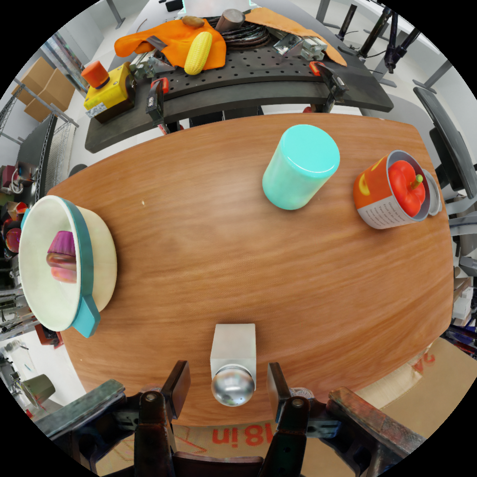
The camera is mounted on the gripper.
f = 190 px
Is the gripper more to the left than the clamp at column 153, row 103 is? No.
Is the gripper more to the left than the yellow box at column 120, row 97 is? No.
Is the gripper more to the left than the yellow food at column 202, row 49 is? No.
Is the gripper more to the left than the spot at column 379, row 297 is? Yes.
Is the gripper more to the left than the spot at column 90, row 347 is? No.
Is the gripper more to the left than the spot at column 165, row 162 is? No.
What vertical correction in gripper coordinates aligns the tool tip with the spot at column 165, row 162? Up by 0.169 m.
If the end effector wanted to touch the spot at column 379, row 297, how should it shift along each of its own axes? Right by 0.156 m, then up by 0.029 m, then forward by 0.049 m.
